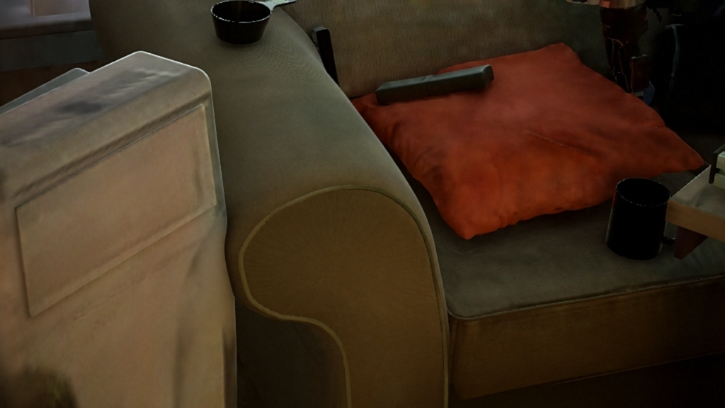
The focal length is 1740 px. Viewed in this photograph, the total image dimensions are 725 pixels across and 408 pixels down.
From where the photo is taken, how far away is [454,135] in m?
2.601

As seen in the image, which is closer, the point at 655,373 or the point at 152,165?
the point at 152,165

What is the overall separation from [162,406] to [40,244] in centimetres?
34.3

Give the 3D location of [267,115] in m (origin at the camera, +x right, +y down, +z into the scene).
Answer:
(-0.126, -0.118, 2.332)

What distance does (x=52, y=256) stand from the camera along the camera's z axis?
1934 mm

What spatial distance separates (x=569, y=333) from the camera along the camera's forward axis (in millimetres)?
2483

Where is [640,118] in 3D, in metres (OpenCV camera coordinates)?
(0.423, -0.130, 2.656)

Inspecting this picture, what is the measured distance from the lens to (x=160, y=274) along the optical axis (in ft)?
6.928

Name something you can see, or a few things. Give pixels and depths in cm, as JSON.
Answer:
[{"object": "black measuring cup", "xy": [243, 16], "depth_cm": 257.1}, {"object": "black mug", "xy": [643, 233], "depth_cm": 253.2}, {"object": "orange pillow", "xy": [575, 127], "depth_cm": 262.6}, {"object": "remote control", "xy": [402, 86], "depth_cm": 273.0}]

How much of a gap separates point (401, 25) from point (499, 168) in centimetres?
37.6

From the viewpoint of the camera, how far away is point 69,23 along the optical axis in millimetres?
3062

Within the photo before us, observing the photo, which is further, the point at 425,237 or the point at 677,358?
the point at 677,358

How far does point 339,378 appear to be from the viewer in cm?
236.9

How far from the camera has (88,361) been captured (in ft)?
6.652

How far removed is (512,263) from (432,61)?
18.21 inches

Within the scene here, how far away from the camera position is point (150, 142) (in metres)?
2.048

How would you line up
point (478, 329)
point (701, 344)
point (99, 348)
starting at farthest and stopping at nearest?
point (701, 344), point (478, 329), point (99, 348)

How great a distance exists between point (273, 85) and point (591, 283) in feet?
1.764
